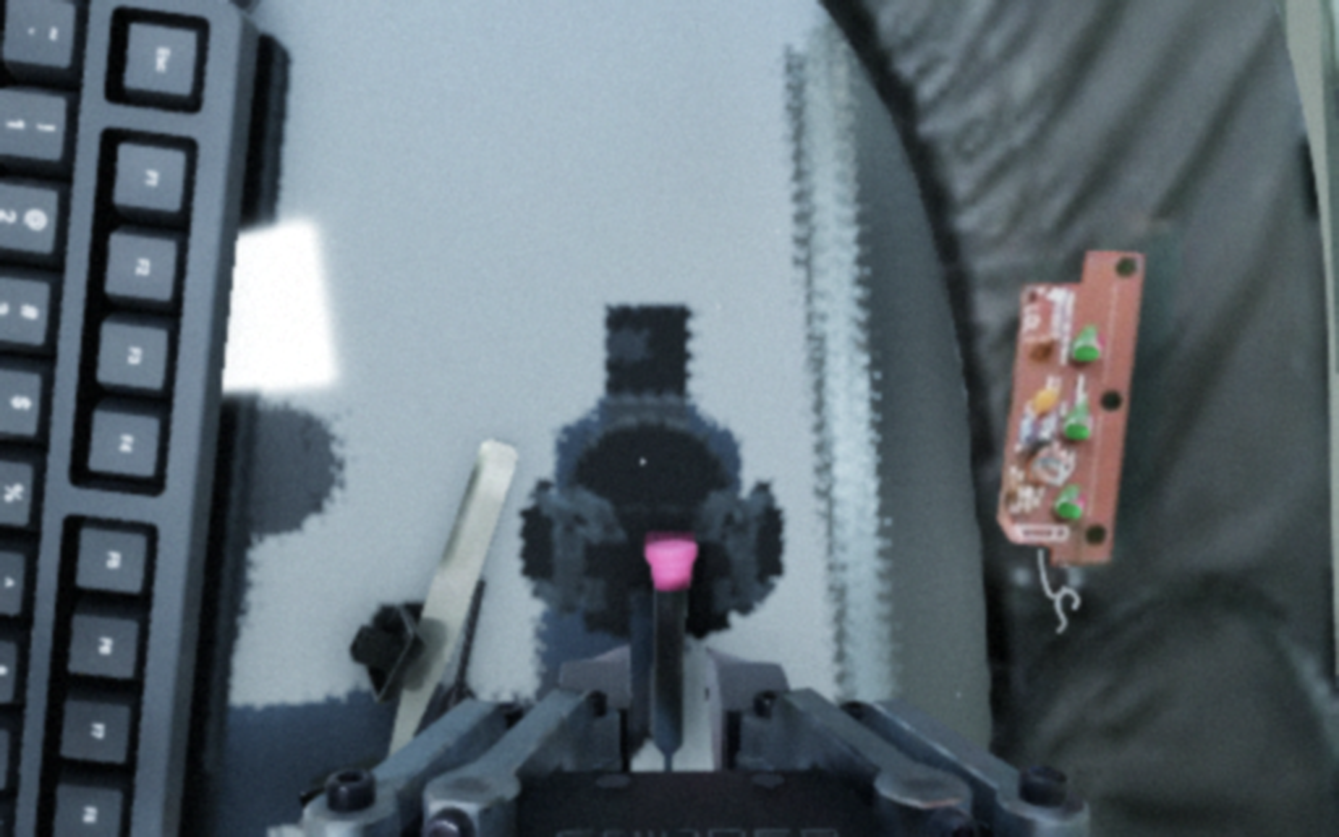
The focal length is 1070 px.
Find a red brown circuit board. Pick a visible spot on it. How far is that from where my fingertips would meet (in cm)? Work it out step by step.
Where the fingertips would meet: at (666, 657), depth ≈ 23.5 cm
Red brown circuit board: at (1039, 503), depth ≈ 24.0 cm
Forward = object depth - fingertip depth = 24.0 - 23.5 = 0.5 cm
Right of the fingertips ≈ 8.4 cm
Down from the fingertips ≈ -3.4 cm
Total distance = sqrt(forward^2 + right^2 + down^2) = sqrt(0.5^2 + 8.4^2 + (-3.4)^2) = 9.1 cm
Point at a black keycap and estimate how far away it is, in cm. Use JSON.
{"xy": [383, 673], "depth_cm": 24.2}
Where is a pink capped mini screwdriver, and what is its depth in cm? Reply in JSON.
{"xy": [668, 741], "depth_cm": 24.2}
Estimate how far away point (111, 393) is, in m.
0.23
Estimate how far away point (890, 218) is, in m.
0.24
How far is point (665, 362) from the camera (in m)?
0.24
